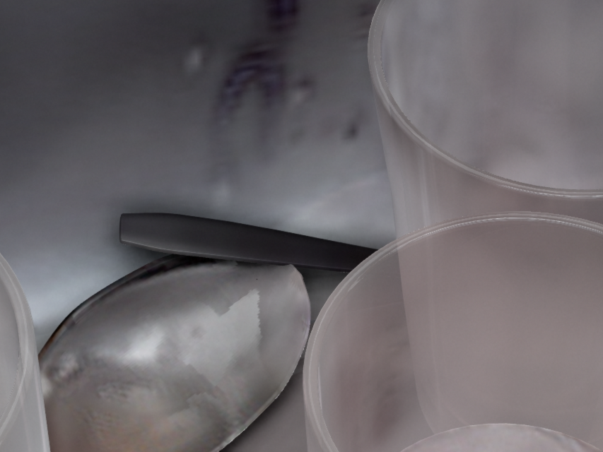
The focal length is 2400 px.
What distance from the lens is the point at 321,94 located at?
1.651ft

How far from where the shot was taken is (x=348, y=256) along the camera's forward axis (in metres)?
0.502

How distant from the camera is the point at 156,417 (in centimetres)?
48.5

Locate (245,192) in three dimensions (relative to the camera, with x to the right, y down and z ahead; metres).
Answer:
(-0.012, -0.007, 0.511)

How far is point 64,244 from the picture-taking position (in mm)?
505

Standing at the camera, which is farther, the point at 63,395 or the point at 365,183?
the point at 365,183

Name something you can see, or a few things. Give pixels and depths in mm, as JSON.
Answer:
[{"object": "black-handled utensil", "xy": [225, 232], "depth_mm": 498}]

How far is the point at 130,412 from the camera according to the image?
0.485 metres

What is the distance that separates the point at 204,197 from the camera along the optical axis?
1.669 feet

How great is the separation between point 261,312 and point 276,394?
0.020 metres

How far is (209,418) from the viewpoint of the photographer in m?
0.483

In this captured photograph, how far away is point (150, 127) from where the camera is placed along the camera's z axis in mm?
496

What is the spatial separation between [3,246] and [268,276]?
56mm

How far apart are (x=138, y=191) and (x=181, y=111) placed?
0.068 feet

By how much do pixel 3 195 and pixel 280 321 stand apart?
6.3cm

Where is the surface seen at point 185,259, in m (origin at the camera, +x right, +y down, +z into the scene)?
(-0.024, 0.007, 0.498)
